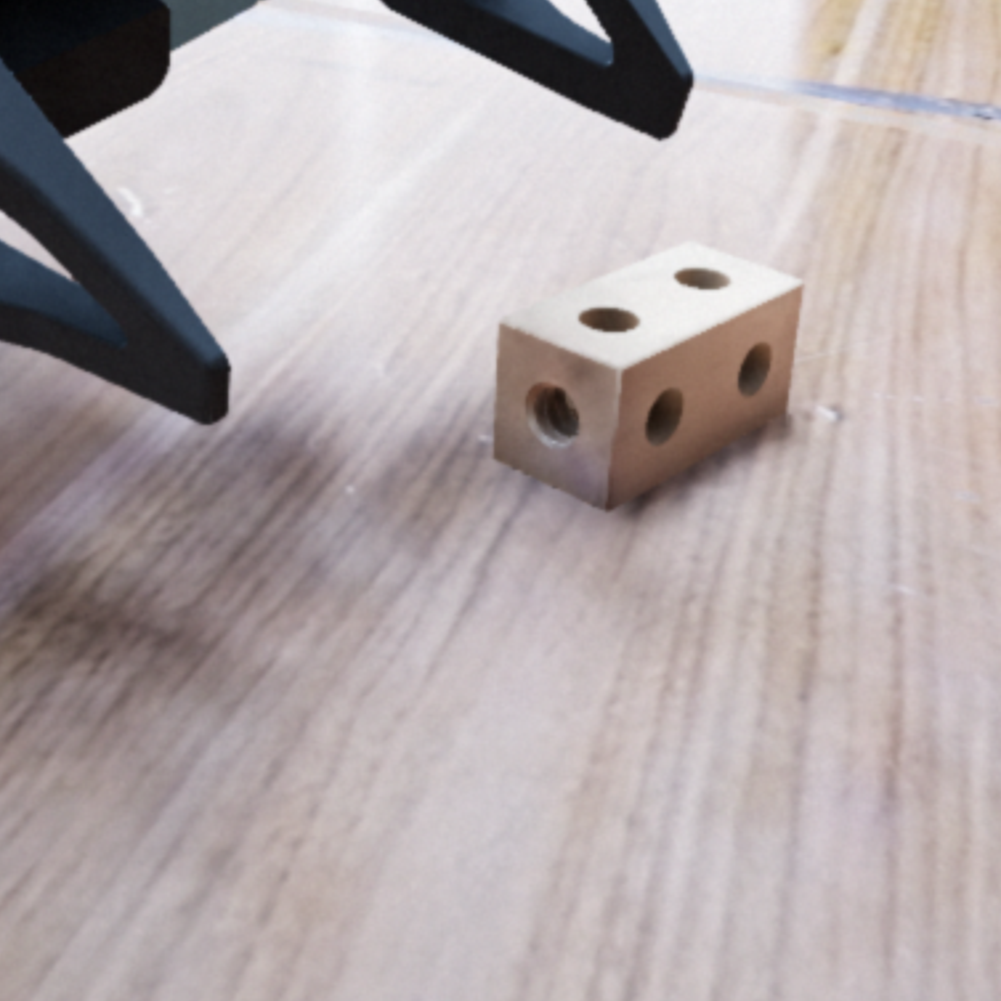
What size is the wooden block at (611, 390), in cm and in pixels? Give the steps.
Physical size ≈ 6.8 cm
Edges: (493, 439), (798, 315)
Size in the image = √((798 - 493)² + (439 - 315)²) = 329 px
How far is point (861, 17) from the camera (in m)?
0.674
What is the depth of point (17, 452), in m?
0.318
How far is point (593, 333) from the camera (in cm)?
31.2
